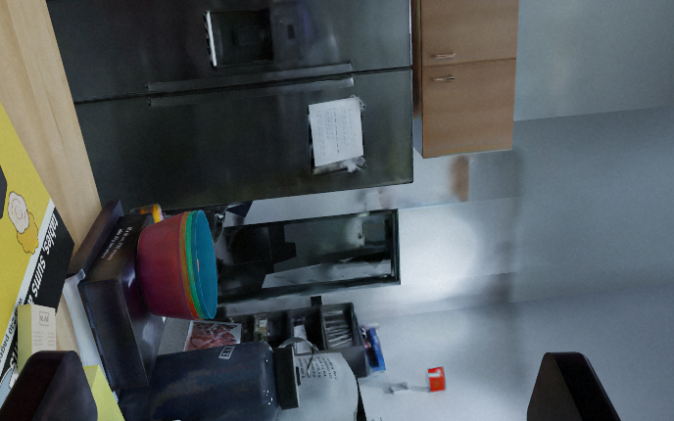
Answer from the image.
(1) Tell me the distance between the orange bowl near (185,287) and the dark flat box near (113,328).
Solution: 7.9 cm.
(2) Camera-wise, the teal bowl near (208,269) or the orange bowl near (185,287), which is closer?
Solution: The orange bowl.
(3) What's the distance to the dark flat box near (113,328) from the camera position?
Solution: 55.7 cm.
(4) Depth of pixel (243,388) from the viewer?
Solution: 62.1 cm.
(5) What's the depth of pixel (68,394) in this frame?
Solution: 9.9 cm.
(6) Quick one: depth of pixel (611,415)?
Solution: 9.1 cm.
